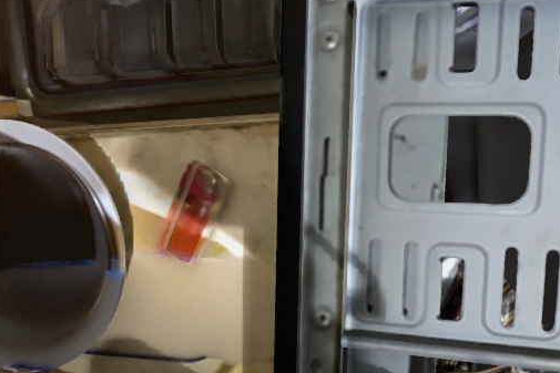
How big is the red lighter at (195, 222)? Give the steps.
Real span: about 7.7 cm
Edges: (180, 260), (216, 171)
Span in the image = sqrt((216 - 180)^2 + (260 - 171)^2) = 96 px
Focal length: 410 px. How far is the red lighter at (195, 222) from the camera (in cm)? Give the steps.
Depth = focal length * real span / span in the image = 410 * 7.7 / 96 = 32.9 cm
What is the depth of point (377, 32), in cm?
13.6
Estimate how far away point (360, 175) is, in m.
0.14
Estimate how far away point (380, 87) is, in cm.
13.7
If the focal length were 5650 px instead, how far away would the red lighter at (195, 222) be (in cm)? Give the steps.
Depth = focal length * real span / span in the image = 5650 * 7.7 / 96 = 453.2 cm
